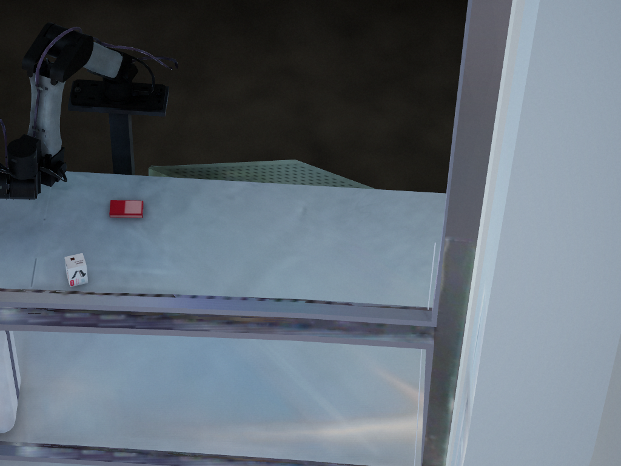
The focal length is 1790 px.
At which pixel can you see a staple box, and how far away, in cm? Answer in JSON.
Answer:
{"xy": [134, 210], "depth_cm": 365.8}

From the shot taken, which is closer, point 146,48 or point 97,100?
point 97,100

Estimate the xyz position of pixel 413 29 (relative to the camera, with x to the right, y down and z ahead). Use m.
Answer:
(0.283, -0.559, 4.927)

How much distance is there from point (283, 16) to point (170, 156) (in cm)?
60.5

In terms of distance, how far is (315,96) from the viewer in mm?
4748

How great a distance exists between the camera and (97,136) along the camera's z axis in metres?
4.63

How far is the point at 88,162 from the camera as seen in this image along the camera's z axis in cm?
457.2

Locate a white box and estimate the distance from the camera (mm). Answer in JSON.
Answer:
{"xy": [78, 265], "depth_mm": 3505}

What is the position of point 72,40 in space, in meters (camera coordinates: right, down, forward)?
(-0.463, -0.373, 3.484)

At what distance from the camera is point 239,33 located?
489.7 cm

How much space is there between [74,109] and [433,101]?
4.020 ft

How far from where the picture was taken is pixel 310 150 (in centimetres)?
462.2

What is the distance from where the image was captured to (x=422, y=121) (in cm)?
470.0

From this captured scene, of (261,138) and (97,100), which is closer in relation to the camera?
(97,100)

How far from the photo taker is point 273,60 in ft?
15.86

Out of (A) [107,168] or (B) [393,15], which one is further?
(B) [393,15]

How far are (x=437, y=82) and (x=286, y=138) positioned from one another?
45.5cm

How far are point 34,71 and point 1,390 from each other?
0.66 m

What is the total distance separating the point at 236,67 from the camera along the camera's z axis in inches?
189.47
